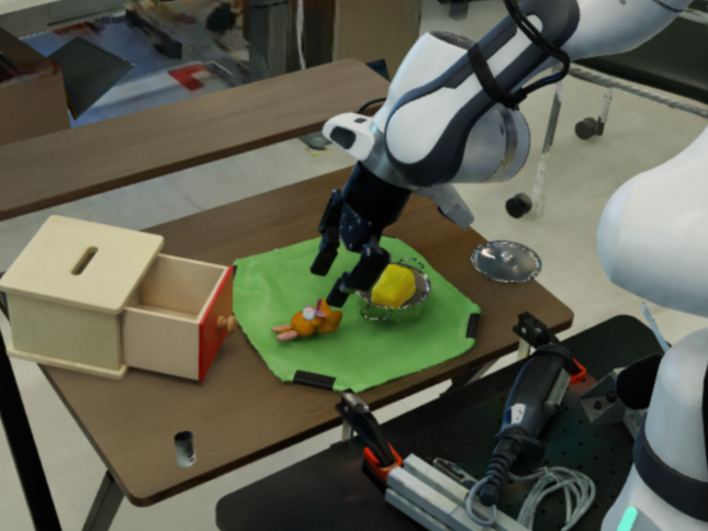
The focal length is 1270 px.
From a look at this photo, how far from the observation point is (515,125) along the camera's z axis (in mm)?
1365

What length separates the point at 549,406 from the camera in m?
1.376

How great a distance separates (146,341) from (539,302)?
523 mm

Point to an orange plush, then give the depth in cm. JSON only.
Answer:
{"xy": [303, 328], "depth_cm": 156.9}

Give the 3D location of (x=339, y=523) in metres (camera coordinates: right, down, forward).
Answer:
(-0.014, 0.261, 1.305)

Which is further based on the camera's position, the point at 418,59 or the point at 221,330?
the point at 221,330

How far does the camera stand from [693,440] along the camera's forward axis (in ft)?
3.512

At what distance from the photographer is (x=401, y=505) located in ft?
4.263

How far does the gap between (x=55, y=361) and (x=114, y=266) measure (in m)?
0.135

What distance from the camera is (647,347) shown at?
155.7 centimetres

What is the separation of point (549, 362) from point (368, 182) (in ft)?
0.945

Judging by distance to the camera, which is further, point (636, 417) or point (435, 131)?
point (636, 417)

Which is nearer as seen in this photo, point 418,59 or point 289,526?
point 289,526

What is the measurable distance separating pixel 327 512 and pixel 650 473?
0.354 metres

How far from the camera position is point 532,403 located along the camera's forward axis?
4.493 ft

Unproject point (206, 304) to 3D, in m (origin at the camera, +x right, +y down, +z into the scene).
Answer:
(-0.170, 0.045, 1.486)

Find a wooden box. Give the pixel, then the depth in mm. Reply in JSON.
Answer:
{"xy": [89, 302], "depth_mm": 1456}

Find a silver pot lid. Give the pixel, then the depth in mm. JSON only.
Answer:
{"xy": [495, 263], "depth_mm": 1738}

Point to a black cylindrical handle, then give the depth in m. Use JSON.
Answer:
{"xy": [524, 408], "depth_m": 1.357}

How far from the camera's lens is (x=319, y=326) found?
1.579 meters

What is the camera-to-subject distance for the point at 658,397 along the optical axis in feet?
3.596
